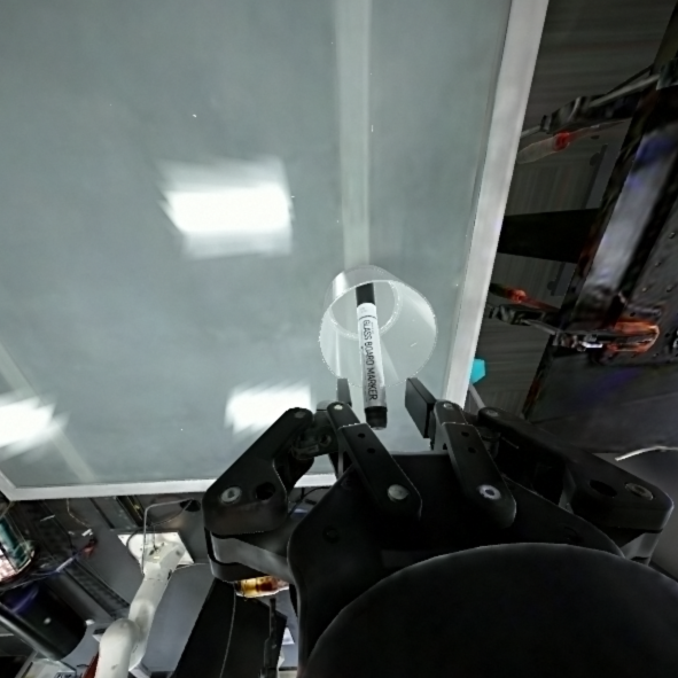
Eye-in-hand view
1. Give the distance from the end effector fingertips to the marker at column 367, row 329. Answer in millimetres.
Looks like 47 mm.
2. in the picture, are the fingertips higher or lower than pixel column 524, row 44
In the picture, the fingertips appear lower than pixel column 524, row 44.
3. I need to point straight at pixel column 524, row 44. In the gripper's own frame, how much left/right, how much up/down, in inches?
You'd move 4.1 in right and 9.1 in up.
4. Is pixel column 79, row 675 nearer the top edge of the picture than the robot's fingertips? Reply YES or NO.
NO.
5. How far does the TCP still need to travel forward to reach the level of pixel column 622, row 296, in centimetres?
I'd say 10.4 cm.
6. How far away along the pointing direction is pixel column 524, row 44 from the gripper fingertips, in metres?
Roughly 0.063 m.
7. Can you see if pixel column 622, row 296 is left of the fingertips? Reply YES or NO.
NO
